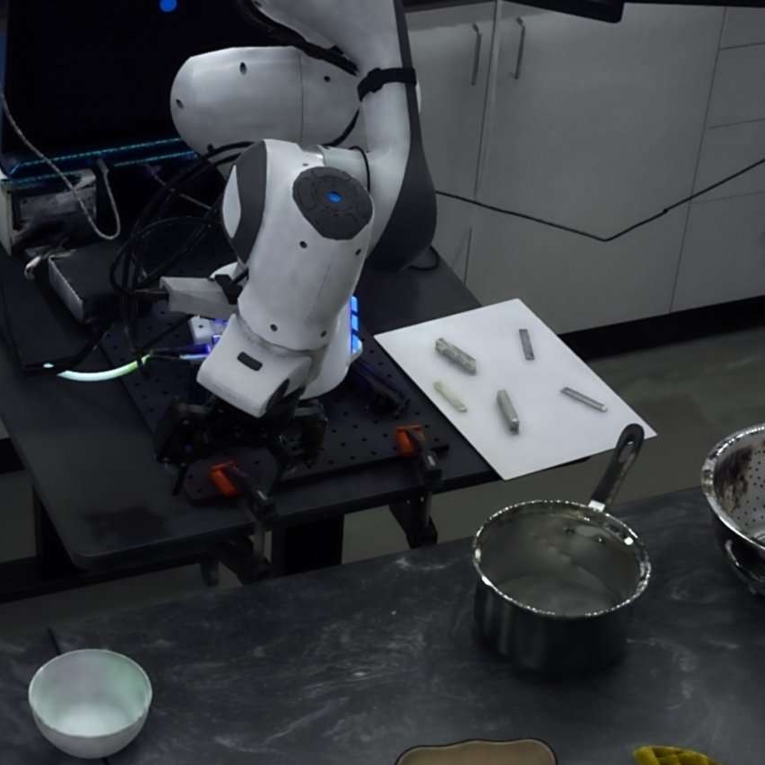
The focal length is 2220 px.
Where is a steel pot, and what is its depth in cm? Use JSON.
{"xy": [566, 627], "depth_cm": 214.5}
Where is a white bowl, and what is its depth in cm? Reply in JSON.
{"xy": [93, 722], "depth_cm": 211.6}
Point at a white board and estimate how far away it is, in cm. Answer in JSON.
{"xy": [554, 441], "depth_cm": 246.4}
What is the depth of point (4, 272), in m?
2.665
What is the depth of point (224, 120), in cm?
222.5
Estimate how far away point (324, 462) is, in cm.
240.5
